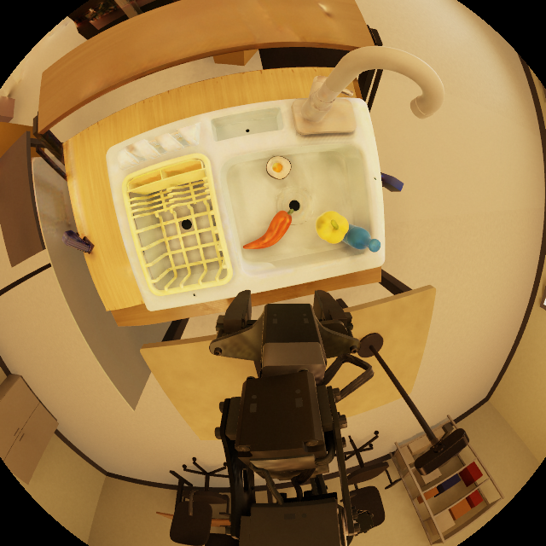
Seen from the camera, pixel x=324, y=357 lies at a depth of 9.0 centimeters.
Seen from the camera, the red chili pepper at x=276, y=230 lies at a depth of 33.3 centimeters.
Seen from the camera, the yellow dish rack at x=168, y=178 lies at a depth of 25.6 centimeters.
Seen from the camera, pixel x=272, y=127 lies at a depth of 28.4 centimeters.
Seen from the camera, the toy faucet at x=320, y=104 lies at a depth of 19.4 centimeters.
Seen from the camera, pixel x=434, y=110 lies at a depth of 12.0 centimeters.
